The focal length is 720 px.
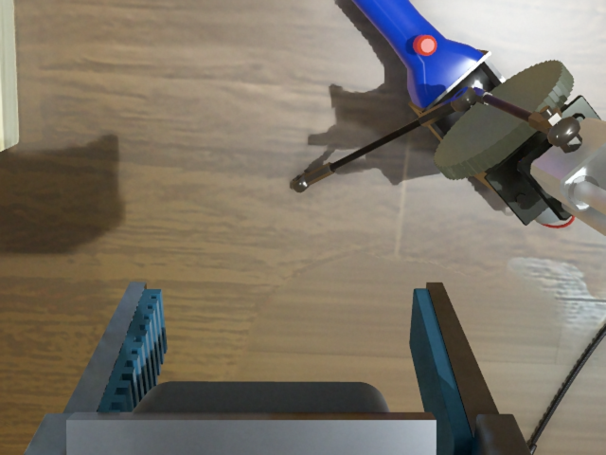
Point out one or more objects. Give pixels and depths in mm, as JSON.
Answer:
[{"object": "black cable", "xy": [543, 425], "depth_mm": 556}, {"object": "tufting gun", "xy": [477, 126], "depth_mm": 407}]

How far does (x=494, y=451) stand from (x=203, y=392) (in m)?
0.06

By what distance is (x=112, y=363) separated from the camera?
13.4cm

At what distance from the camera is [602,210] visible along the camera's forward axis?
26.1 centimetres

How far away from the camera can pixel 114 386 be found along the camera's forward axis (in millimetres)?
129

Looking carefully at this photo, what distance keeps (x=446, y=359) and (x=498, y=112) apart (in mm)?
290

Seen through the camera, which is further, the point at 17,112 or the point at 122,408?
the point at 17,112

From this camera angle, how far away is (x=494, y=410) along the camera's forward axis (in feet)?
0.40

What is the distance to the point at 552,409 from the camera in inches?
21.76

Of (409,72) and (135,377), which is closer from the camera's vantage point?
(135,377)

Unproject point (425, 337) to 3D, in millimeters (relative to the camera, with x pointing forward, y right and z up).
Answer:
(144, 25, -22)

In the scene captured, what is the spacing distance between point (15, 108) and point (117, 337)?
0.38 metres

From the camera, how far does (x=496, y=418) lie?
0.371 feet

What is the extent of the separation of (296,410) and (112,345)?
0.288 feet

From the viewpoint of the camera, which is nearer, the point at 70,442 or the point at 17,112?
the point at 70,442

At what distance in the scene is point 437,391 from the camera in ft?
0.43

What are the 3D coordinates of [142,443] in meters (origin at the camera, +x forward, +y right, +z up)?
(0.052, -0.012, -0.016)

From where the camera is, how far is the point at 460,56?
436 millimetres
